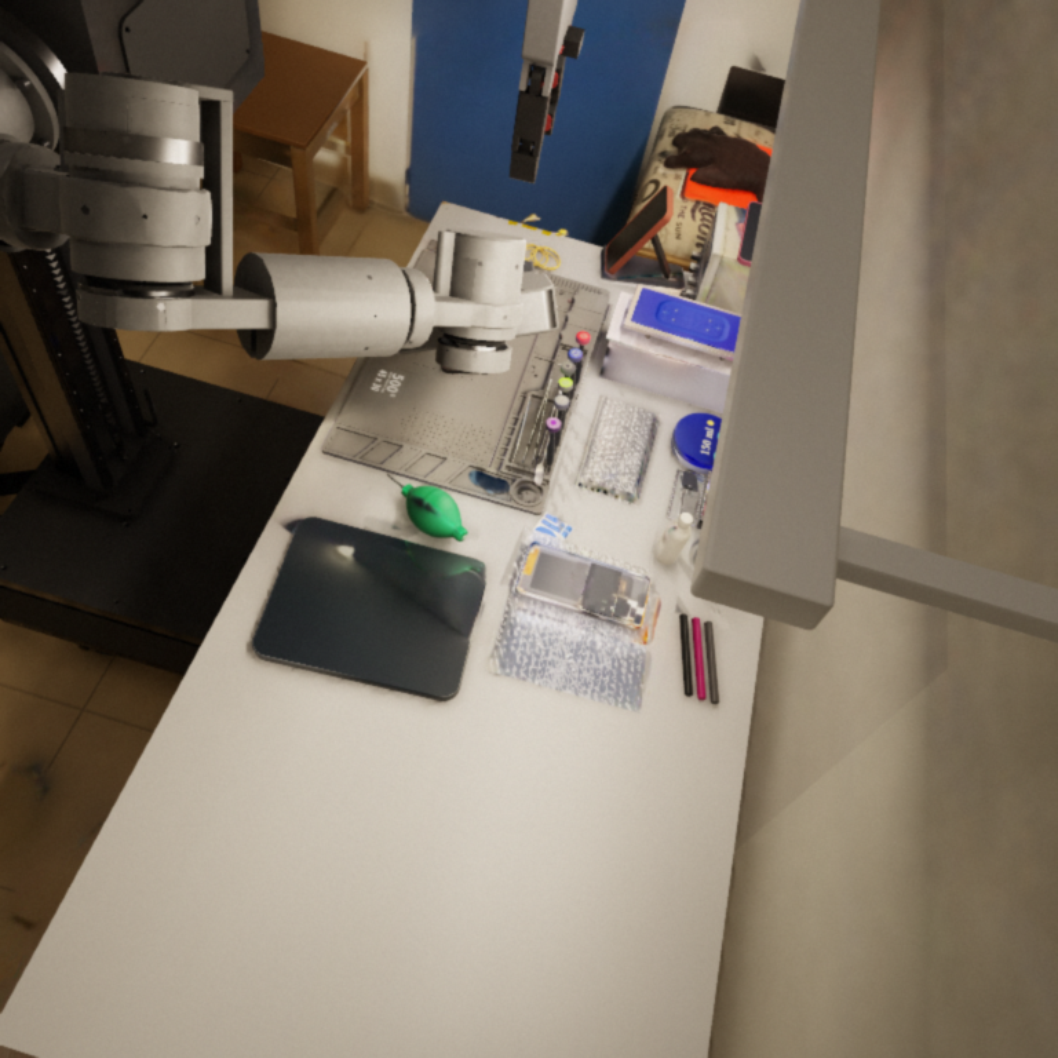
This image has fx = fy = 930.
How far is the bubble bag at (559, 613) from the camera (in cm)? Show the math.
True span ~ 18.1 cm
Edge pixels: (504, 598), (647, 639)
Span in pixels = sqrt((647 - 504)**2 + (639 - 598)**2) = 149 px
Depth = focal length * true span / span in pixels = 930 * 18.1 / 149 = 113.0 cm
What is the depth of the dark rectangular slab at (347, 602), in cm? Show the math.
True span ~ 24.2 cm
Edge pixels: (274, 584), (473, 634)
Span in pixels = sqrt((473 - 274)**2 + (634 - 584)**2) = 205 px
Depth = focal length * true span / span in pixels = 930 * 24.2 / 205 = 109.8 cm
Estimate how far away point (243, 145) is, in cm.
228.2
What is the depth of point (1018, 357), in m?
0.734
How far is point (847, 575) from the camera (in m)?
0.433
